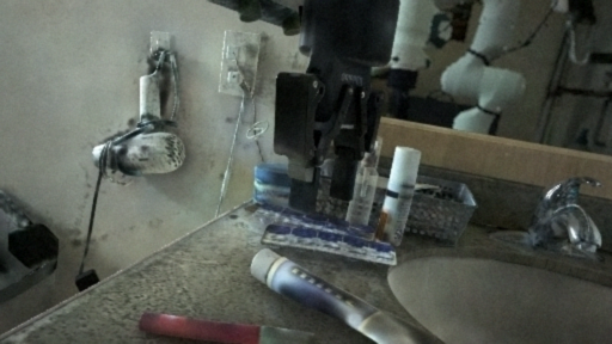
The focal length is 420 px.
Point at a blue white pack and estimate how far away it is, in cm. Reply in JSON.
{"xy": [280, 239], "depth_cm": 46.8}
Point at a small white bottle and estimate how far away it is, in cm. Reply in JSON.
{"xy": [396, 221], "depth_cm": 53.0}
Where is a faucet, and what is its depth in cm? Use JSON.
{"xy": [577, 227], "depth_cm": 50.7}
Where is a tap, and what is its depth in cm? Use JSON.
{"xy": [544, 208], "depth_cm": 61.0}
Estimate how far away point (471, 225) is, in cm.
69.6
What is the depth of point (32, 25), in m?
0.902
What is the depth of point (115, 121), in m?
0.882
